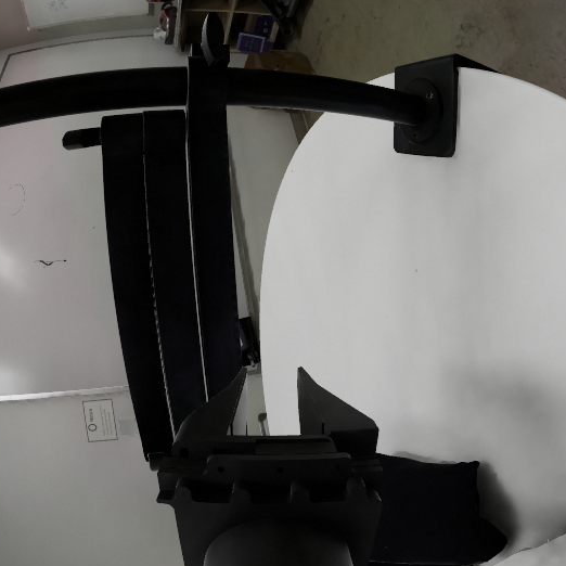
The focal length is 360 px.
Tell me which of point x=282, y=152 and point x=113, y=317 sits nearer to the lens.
Point x=113, y=317

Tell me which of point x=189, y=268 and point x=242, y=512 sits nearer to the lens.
Point x=242, y=512

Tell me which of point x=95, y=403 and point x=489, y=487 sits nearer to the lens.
Point x=489, y=487

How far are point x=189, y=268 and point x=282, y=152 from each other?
1953 millimetres

